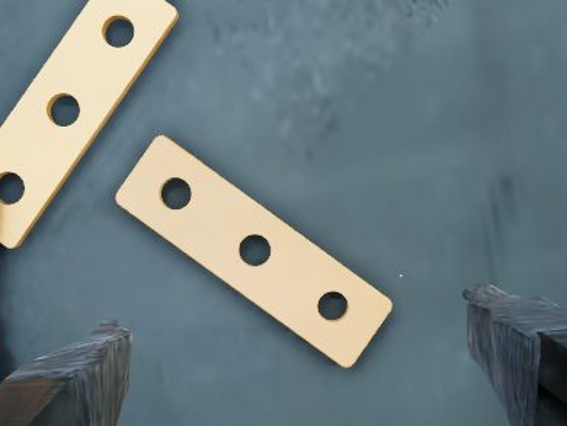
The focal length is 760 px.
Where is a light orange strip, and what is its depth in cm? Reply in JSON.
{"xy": [290, 274], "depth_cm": 28.5}
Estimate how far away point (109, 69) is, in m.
0.284
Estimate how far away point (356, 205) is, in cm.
29.0
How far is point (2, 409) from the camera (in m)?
0.106
